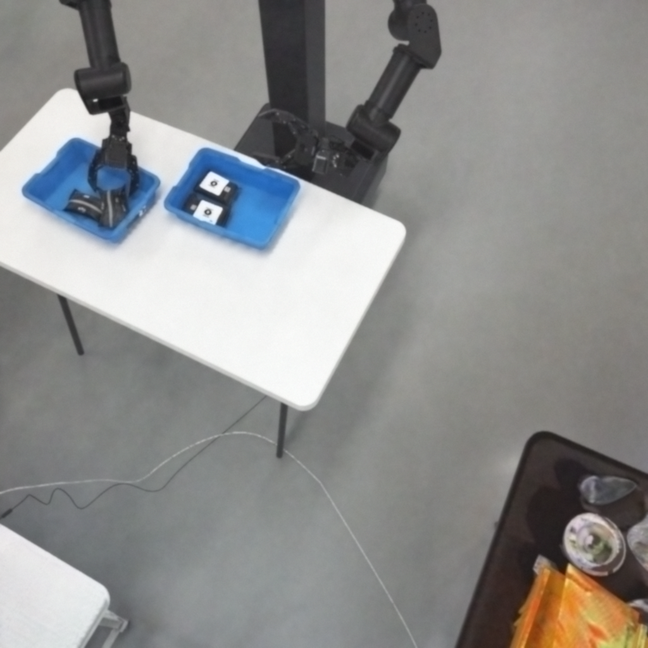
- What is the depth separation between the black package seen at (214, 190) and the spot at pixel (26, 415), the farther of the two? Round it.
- by 0.5 m
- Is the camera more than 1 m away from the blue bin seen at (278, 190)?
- yep
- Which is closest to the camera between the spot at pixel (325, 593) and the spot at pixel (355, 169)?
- The spot at pixel (325, 593) is closer.
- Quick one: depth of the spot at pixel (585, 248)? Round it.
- I'd estimate 2.7 m.
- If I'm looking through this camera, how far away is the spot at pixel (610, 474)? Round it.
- Roughly 1.5 m.
